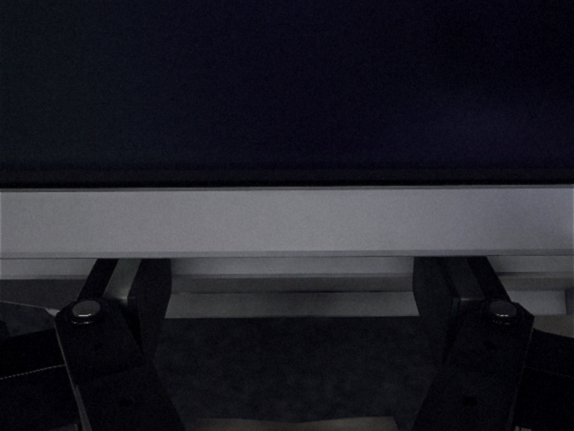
Q1. fingertips—point [230, 54] distance?
A1. 1.9 inches

Q2. Suppose you drive the end effector forward by 20 inches. Would you still come up short of point [511, 296]? Return a boolean.
A2. false

Q3. Please find the distance between point [352, 27] and the gripper's fingertips.
A3. 2.2 inches

Q4. In order to align with point [511, 296], should the arm translate left or right?
A4. right

Q5. Homework: in the wrist camera image, how far above or below the gripper axis is point [511, 296]?
A5. down: 6.3 inches

